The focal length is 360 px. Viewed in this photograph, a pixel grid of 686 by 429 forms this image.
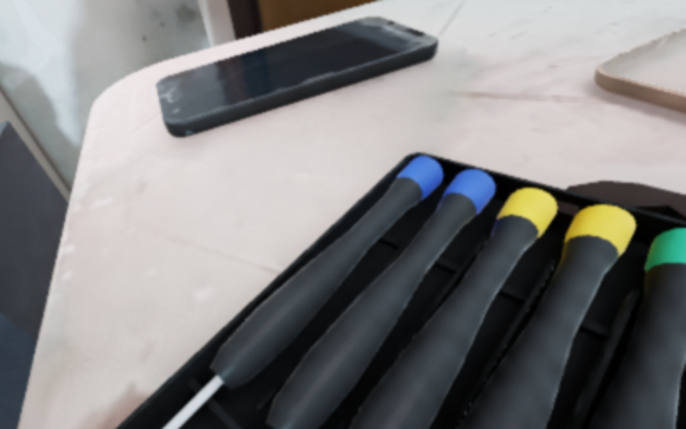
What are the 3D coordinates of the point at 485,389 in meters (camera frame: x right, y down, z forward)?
(0.023, 0.030, 0.064)

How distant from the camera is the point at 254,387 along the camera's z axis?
0.230ft

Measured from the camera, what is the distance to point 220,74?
19.9 centimetres

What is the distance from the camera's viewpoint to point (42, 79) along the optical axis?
1.960 feet

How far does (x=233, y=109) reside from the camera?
166mm

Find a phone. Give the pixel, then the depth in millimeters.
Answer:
(240, 98), 172 millimeters

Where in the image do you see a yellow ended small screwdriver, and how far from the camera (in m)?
(401, 396), 0.060 m

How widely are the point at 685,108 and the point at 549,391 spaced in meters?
0.123

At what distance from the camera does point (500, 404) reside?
0.060 meters

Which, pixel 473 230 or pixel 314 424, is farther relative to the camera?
pixel 473 230

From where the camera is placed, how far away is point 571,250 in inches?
3.41

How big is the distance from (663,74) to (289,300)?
17.0cm

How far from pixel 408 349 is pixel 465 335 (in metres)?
0.011

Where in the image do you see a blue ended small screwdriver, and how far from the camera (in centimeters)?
(369,320), 7.1 centimeters

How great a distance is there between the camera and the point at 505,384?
0.063 metres

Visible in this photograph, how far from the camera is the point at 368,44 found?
0.683 feet

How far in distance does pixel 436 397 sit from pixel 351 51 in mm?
182

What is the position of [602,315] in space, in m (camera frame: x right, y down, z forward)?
(0.050, 0.021, 0.083)

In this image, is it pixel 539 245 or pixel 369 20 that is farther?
pixel 369 20
